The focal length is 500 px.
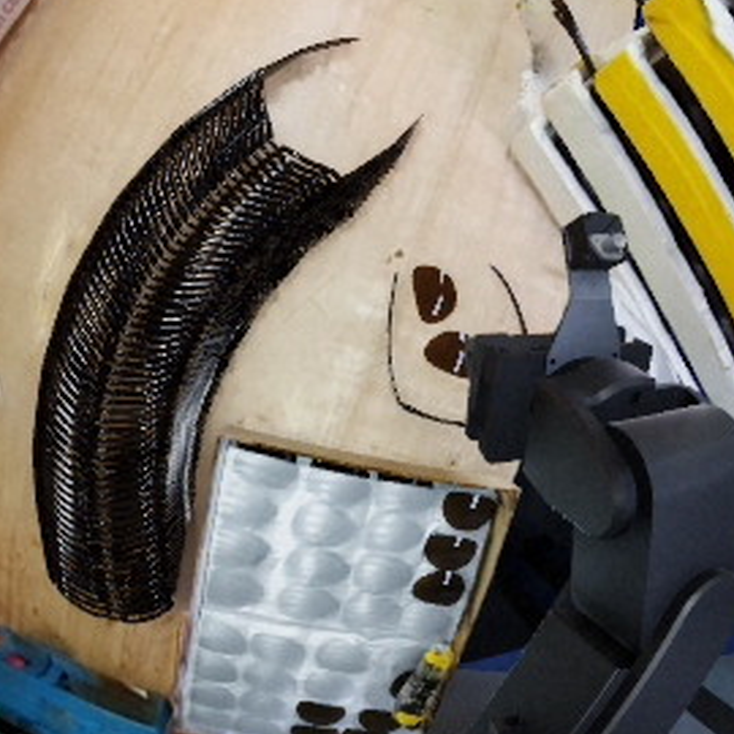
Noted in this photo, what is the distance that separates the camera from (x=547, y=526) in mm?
1091

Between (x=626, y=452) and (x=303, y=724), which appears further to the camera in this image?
(x=303, y=724)

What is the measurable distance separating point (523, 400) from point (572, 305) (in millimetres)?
56

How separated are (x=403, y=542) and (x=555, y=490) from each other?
319 millimetres

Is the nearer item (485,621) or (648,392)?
(648,392)

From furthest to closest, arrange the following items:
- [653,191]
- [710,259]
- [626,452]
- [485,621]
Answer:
[485,621]
[653,191]
[710,259]
[626,452]

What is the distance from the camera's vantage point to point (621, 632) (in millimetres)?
173

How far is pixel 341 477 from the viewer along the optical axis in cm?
48.6

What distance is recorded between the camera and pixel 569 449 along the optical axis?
199 mm

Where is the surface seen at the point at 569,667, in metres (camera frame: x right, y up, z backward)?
(0.081, -0.137, -0.180)

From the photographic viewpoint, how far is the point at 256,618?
49.2 centimetres

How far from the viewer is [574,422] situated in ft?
0.637

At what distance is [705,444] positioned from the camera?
165 millimetres

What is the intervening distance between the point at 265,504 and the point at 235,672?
23.0cm

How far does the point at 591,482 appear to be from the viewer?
0.182 meters

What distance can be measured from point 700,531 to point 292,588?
425mm

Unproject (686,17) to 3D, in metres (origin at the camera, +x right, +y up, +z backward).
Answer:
(0.184, 0.190, -0.189)
